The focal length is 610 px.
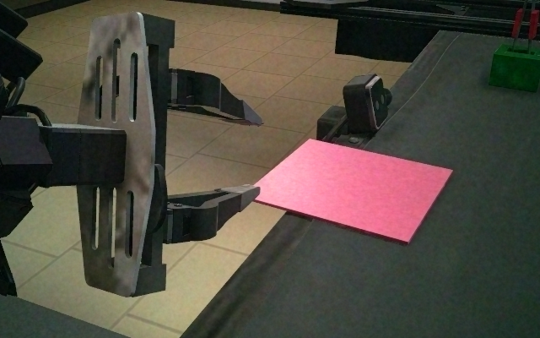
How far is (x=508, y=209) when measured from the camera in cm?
44.8

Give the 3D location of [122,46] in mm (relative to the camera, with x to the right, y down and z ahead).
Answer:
(-78, -65, 322)

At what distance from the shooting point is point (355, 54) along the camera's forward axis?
123.0cm

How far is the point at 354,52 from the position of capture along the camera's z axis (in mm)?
1229

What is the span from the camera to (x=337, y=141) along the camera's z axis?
0.555 m

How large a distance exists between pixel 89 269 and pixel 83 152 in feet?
0.258

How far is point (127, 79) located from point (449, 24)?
0.711 m

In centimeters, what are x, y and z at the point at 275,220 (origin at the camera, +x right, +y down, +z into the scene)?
(1.7, 15.9, 187.2)

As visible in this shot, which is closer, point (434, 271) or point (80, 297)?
point (434, 271)

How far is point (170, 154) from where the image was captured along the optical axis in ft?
7.524

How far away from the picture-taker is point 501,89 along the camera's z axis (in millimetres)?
683

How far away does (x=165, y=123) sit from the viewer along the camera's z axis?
33.3 cm

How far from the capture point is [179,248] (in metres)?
1.742

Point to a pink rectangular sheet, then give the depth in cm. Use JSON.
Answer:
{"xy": [321, 177], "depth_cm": 48.8}

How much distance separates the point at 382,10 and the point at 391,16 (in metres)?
0.017

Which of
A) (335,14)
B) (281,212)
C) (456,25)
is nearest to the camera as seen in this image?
(456,25)

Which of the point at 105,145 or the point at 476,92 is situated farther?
the point at 476,92

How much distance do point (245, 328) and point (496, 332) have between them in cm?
13.7
